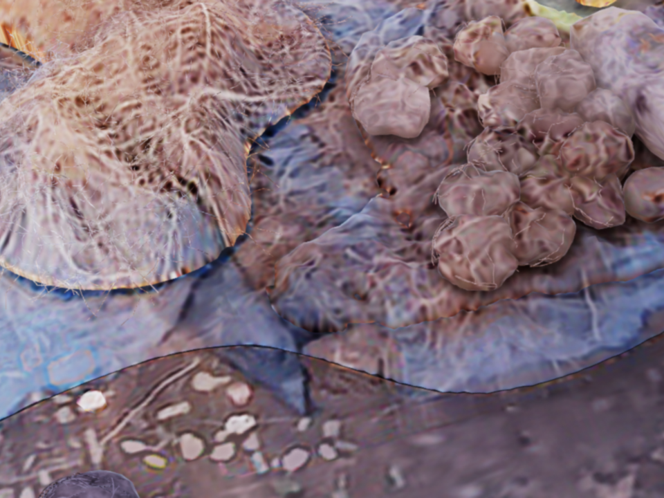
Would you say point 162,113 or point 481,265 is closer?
point 481,265

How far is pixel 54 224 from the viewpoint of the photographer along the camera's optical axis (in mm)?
772

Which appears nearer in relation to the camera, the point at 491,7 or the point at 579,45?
the point at 579,45

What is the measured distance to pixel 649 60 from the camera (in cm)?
78.6

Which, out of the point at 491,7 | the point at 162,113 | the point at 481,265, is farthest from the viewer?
the point at 491,7

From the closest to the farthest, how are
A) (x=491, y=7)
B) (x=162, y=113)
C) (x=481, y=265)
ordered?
1. (x=481, y=265)
2. (x=162, y=113)
3. (x=491, y=7)

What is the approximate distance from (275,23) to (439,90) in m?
0.103

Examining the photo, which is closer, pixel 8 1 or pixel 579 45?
pixel 579 45

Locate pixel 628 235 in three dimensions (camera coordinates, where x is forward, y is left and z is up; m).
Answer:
(0.768, -0.142, 0.006)

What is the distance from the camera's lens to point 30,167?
2.531 feet

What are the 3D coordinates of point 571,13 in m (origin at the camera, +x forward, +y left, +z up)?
(0.864, -0.129, 0.127)

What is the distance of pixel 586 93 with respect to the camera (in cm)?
78.7

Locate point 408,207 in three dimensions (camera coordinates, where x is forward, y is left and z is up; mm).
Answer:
(795, -38, 21)

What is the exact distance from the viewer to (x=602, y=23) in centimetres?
80.5

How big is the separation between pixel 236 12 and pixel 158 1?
0.136ft

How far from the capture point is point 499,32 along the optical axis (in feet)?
2.736

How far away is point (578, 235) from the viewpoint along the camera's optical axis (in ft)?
2.505

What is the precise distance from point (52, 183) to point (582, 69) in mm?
266

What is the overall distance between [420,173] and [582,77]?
9.3 centimetres

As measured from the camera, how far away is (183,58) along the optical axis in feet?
2.603

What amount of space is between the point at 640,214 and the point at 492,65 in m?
0.116

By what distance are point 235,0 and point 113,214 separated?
14.8 cm

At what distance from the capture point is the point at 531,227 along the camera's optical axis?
2.473 ft
